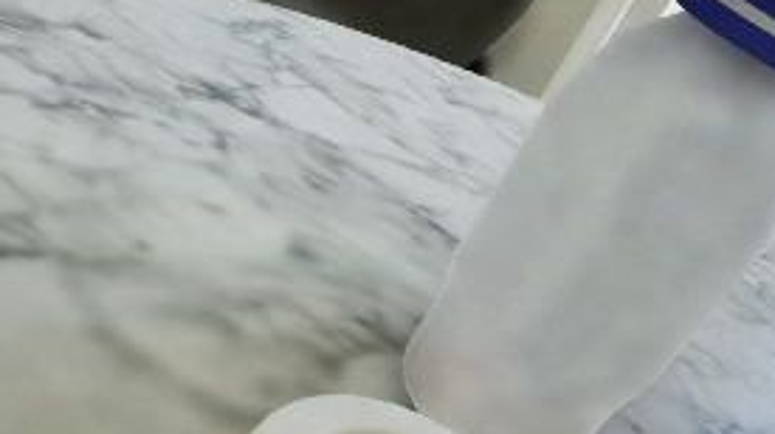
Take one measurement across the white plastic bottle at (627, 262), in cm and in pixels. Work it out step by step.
Real size ≈ 5.9 cm
Edges: (496, 180), (710, 315)
Size in pixels = √((710 − 496)² + (315 − 180)²) = 253 px
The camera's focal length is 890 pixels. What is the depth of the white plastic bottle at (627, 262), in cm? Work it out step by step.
Distance = focal length × real size ÷ size in pixels = 890 × 5.9 ÷ 253 = 20.8 cm
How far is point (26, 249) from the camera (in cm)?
21.7
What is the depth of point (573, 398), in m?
0.213
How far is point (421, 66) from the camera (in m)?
0.488
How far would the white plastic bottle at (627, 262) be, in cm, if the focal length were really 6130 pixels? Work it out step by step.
Distance = focal length × real size ÷ size in pixels = 6130 × 5.9 ÷ 253 = 143.0 cm
